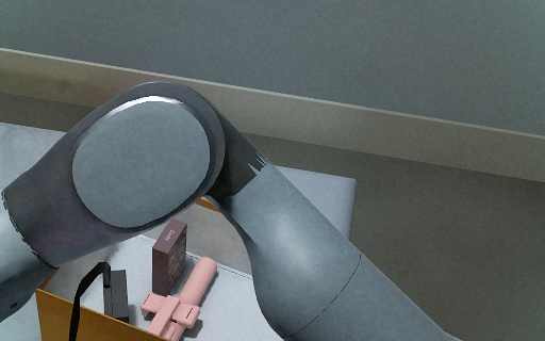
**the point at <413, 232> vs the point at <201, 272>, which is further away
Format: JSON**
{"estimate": "point at <413, 232>"}

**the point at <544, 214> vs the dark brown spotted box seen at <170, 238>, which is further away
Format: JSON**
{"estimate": "point at <544, 214>"}

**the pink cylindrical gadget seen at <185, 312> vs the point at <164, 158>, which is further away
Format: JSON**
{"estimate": "pink cylindrical gadget seen at <185, 312>"}

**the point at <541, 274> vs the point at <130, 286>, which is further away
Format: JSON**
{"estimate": "point at <541, 274>"}

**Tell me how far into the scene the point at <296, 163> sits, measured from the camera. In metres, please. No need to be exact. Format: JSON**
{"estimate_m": 2.1}

